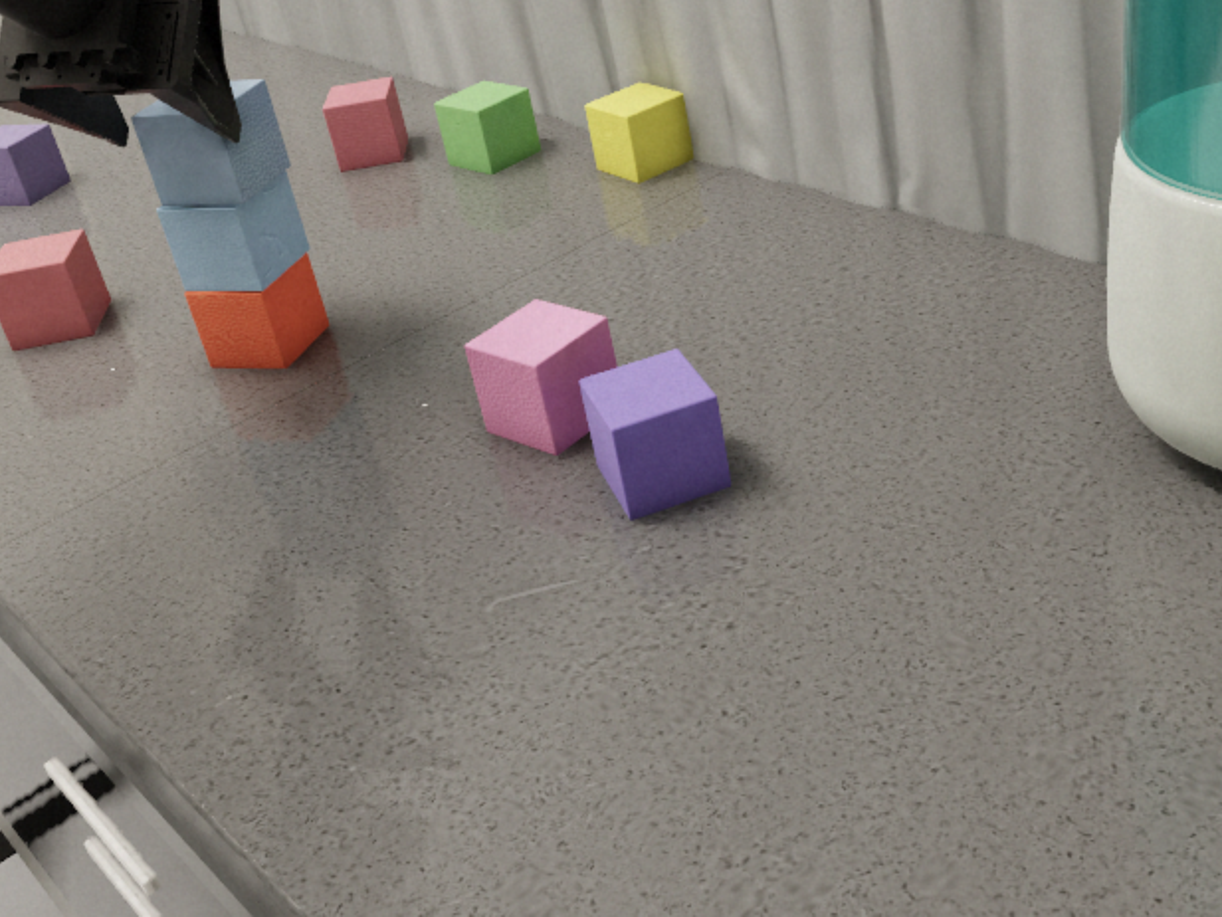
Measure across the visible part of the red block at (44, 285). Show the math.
Actual span ≈ 7.4 cm
Edge pixels: (35, 238), (56, 342)
Span in the image = √((56 − 35)² + (342 − 238)²) = 106 px
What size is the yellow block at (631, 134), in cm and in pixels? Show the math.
Actual span ≈ 7.4 cm
Edge pixels: (592, 142), (688, 123)
Span in the image = √((688 − 592)² + (142 − 123)²) = 98 px
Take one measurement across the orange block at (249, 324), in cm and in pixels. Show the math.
Actual span ≈ 7.6 cm
Edge pixels: (202, 340), (322, 302)
Span in the image = √((322 − 202)² + (340 − 302)²) = 126 px
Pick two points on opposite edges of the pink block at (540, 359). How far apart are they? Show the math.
Actual span ≈ 7.6 cm
Edge pixels: (513, 441), (558, 305)
Span in the image = √((558 − 513)² + (441 − 305)²) = 143 px
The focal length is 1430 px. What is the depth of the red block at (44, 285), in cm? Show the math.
Depth = focal length × actual span ÷ span in the image = 1430 × 7.4 ÷ 106 = 99.8 cm
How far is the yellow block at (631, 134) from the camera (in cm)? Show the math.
Depth = focal length × actual span ÷ span in the image = 1430 × 7.4 ÷ 98 = 108.0 cm
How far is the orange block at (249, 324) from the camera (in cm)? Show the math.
Depth = focal length × actual span ÷ span in the image = 1430 × 7.6 ÷ 126 = 86.3 cm
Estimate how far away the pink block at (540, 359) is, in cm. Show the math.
Depth = focal length × actual span ÷ span in the image = 1430 × 7.6 ÷ 143 = 76.0 cm
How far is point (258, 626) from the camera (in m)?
0.65
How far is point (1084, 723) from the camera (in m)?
0.52
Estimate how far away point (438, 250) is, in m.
0.99
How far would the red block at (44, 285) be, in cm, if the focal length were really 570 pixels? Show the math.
Depth = focal length × actual span ÷ span in the image = 570 × 7.4 ÷ 106 = 39.8 cm
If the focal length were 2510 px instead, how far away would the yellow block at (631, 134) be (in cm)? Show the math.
Depth = focal length × actual span ÷ span in the image = 2510 × 7.4 ÷ 98 = 189.5 cm
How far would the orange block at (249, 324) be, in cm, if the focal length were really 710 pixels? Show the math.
Depth = focal length × actual span ÷ span in the image = 710 × 7.6 ÷ 126 = 42.8 cm
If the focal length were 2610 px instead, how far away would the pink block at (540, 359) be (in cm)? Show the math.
Depth = focal length × actual span ÷ span in the image = 2610 × 7.6 ÷ 143 = 138.7 cm
